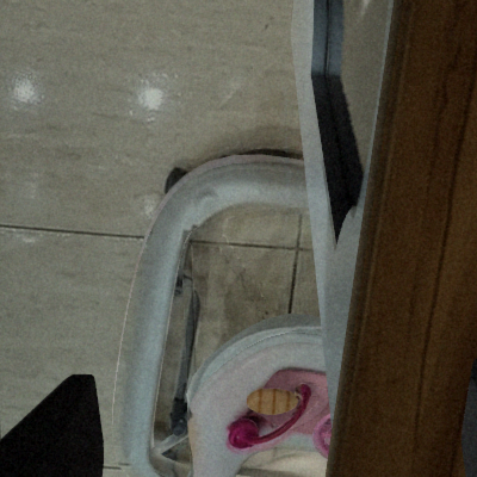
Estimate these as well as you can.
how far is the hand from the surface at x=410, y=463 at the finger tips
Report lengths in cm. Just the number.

22.2

